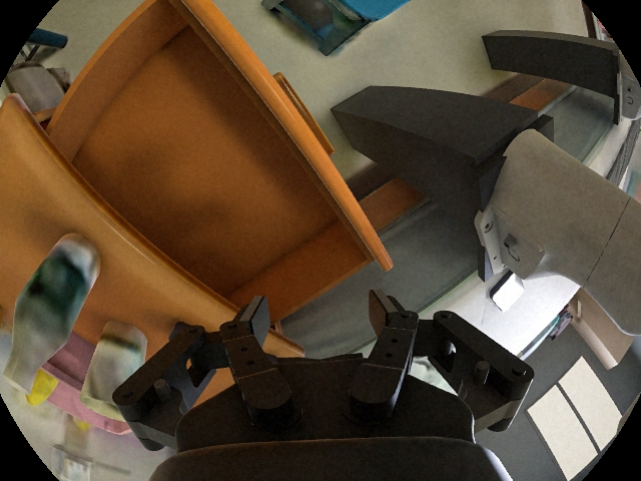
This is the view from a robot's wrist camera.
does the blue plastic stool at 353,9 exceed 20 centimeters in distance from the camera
Yes.
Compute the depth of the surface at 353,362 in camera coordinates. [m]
0.076
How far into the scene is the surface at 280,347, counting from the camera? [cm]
32.1
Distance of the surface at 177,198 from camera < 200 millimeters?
No.
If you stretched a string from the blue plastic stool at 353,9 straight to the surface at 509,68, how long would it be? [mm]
688
